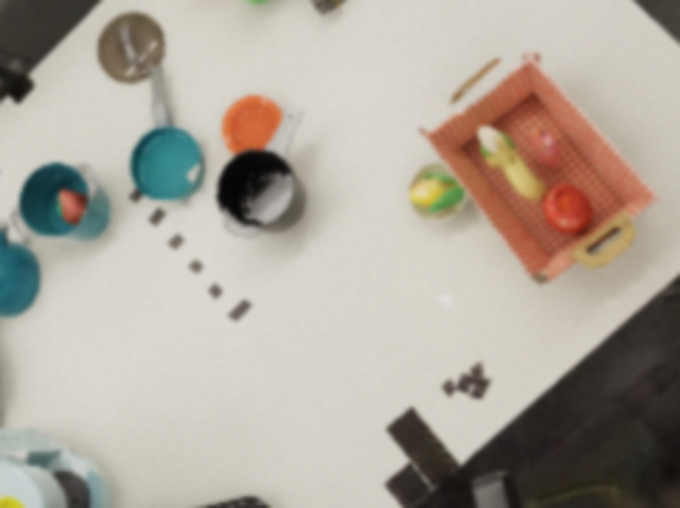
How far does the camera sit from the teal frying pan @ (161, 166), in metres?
1.54 m.
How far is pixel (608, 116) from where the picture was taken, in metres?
1.39 m.
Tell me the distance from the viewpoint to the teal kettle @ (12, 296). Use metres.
1.52 m.
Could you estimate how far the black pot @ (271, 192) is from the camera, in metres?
1.49 m.
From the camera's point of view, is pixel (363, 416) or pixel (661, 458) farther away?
Pixel (661, 458).
